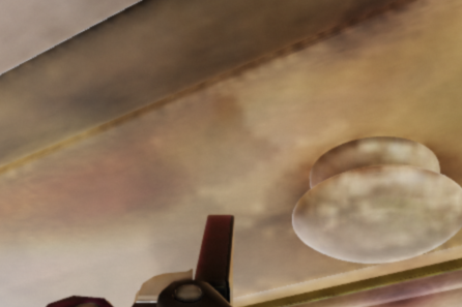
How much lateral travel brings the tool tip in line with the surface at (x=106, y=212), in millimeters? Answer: 69 left
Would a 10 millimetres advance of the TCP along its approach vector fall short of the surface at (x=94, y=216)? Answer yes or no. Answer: yes
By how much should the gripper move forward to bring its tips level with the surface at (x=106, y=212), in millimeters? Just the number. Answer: 20
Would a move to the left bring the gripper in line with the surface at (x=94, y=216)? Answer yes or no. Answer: yes
